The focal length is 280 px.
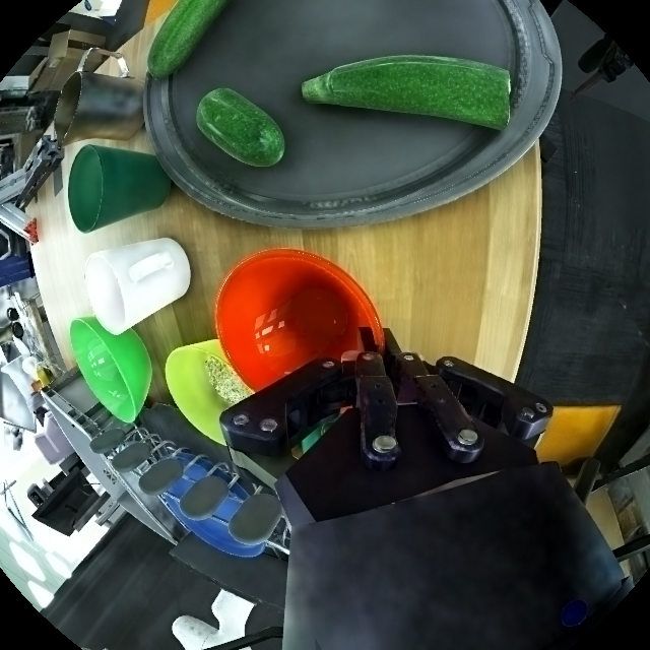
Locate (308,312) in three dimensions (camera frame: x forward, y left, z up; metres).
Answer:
(0.206, 0.012, 0.009)

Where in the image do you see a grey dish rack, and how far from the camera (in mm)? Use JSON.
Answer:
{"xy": [258, 529], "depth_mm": 184}

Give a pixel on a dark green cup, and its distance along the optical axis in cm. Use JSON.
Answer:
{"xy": [117, 197], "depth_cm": 15.8}

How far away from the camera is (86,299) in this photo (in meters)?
0.341

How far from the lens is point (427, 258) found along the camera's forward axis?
180 mm

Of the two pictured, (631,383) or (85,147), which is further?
(631,383)

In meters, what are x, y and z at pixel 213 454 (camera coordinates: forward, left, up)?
(0.329, 0.150, -0.175)

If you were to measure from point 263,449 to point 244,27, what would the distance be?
29.8 cm

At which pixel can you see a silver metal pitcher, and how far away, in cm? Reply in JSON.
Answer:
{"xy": [114, 113], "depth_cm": 15.5}

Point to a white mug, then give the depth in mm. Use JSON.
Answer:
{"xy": [121, 304], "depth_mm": 223}

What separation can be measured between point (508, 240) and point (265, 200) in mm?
177

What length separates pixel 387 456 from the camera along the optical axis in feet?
0.216

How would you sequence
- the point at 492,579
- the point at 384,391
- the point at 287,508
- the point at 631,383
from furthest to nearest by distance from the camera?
the point at 631,383, the point at 384,391, the point at 287,508, the point at 492,579

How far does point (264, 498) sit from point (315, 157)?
28.5 centimetres

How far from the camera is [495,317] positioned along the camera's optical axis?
0.589 ft

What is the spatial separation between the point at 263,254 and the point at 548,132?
1.061 m

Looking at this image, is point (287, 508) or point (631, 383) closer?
point (287, 508)

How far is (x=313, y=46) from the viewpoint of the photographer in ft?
0.433

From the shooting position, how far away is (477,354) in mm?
195

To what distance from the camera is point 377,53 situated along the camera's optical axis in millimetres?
125

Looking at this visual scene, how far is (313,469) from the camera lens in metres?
0.068
